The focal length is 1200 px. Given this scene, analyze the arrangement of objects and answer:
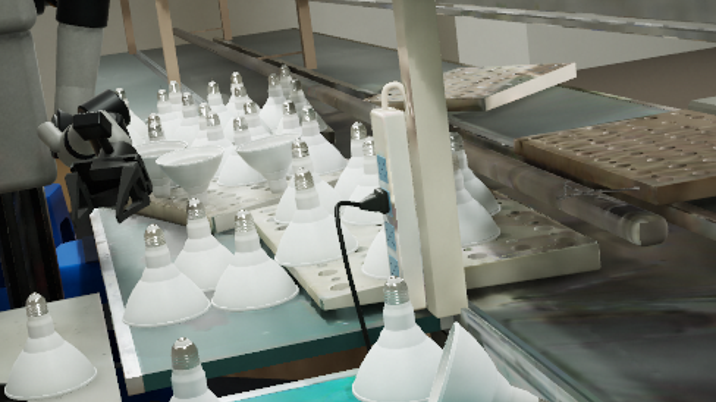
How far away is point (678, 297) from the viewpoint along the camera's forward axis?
1.431 meters

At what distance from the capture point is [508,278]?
5.053ft

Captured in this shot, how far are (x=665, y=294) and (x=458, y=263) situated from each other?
253 mm

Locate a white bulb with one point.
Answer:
(38,379)

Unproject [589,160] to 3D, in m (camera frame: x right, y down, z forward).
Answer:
(0.394, -0.069, 2.041)

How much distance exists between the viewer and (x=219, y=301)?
1.602m

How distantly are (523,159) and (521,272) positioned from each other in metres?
0.834

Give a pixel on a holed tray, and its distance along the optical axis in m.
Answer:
(539, 247), 1.569 m

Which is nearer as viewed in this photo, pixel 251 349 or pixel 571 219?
pixel 251 349

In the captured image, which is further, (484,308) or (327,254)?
(327,254)

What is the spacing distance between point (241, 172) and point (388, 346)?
993mm

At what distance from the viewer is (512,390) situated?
113.2cm

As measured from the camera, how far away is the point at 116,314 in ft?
5.360

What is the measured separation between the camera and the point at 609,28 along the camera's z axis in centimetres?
207.2

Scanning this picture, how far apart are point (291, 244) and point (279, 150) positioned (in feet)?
1.429

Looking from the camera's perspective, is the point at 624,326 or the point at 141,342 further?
the point at 141,342

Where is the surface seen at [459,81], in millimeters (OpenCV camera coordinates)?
(277, -325, 3253)

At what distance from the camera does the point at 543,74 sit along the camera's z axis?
3.189m

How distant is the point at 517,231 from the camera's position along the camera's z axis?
5.435 feet
